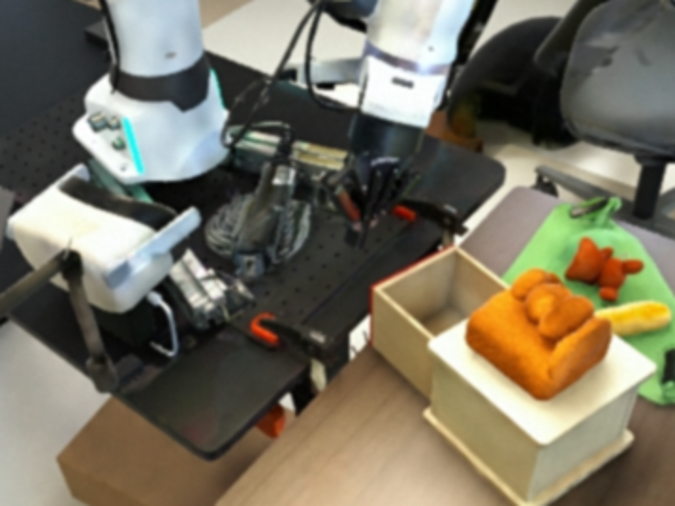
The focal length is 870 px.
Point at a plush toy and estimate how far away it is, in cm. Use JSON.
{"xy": [606, 269], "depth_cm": 99.7}
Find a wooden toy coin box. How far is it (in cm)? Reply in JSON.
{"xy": [546, 458], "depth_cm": 77.7}
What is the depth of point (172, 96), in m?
1.031
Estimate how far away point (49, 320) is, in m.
1.029
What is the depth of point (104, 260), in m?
0.871
